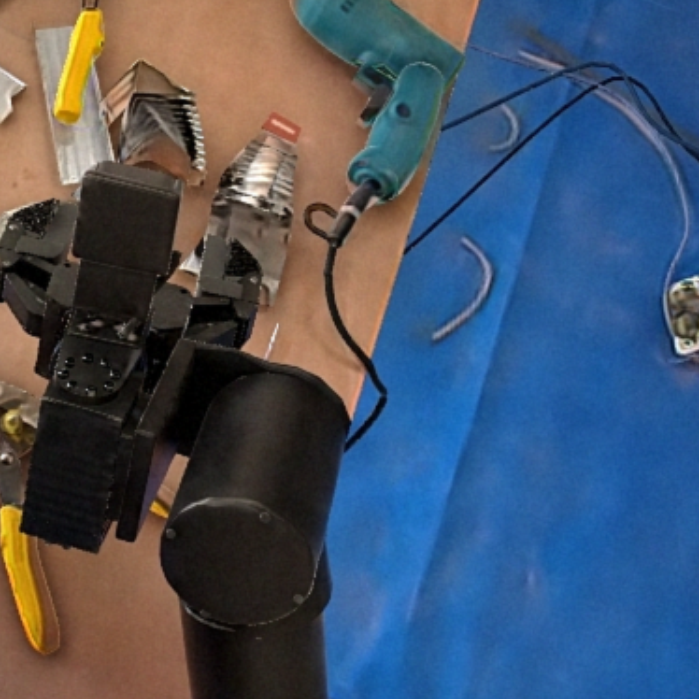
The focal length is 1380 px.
Check: the surface at x=96, y=184 nearer than 300 millimetres to camera?
no
From the surface at x=12, y=43, how far is the black power cable @ x=333, y=313 (mm)?
about 361 millimetres
What's the z-distance of the black power cable @ x=333, y=313 from the camera (mm)?
about 1081 millimetres
Estimate, in the real 3D scene, the distance from the teal electric drill @ x=397, y=142 to the surface at x=172, y=142. Use mm.
about 183 millimetres
How far off is the teal electric drill @ x=397, y=142 from whoever took this picture (mm)?
about 1123 millimetres
farther from camera: the surface at x=329, y=421 or the surface at x=406, y=471?
the surface at x=406, y=471
Next: the surface at x=470, y=163 or the surface at x=172, y=142, which is closer to the camera?
the surface at x=172, y=142
Depth of the surface at x=12, y=43 from the viewer (mm)?
about 1141 millimetres
